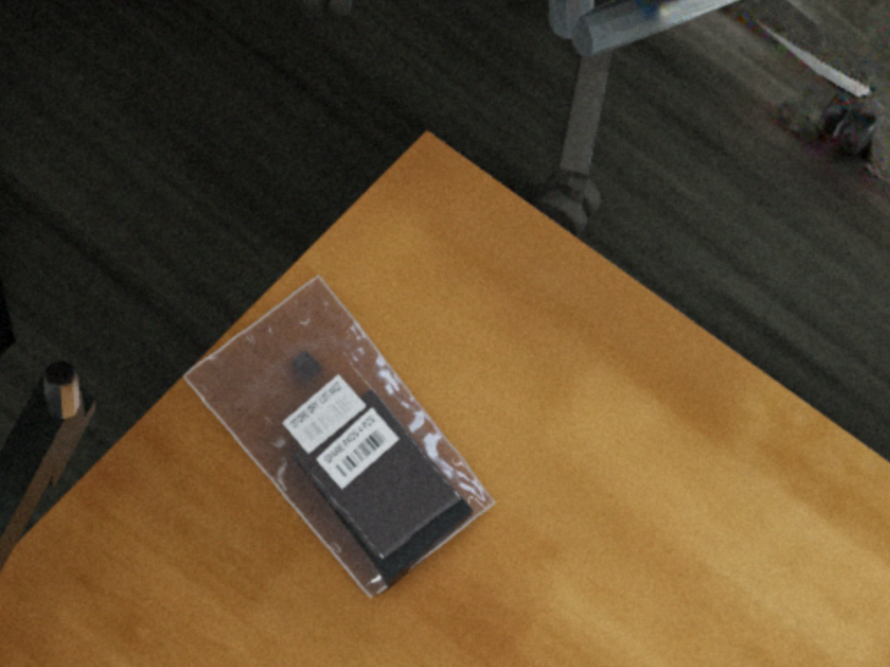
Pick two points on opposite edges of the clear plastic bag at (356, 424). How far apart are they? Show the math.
True size ≈ 11.5 cm
Endpoints: (278, 488), (405, 385)
Size in the image = √((405 - 278)² + (488 - 385)²) = 164 px
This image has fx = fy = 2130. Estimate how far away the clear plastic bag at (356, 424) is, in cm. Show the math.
Distance = focal length × true size / size in the image = 2130 × 11.5 / 164 = 149.4 cm
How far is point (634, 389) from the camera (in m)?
1.472
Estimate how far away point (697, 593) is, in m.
1.414
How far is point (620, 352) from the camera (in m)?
1.483
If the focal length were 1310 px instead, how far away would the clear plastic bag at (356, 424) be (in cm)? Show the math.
Distance = focal length × true size / size in the image = 1310 × 11.5 / 164 = 91.9 cm
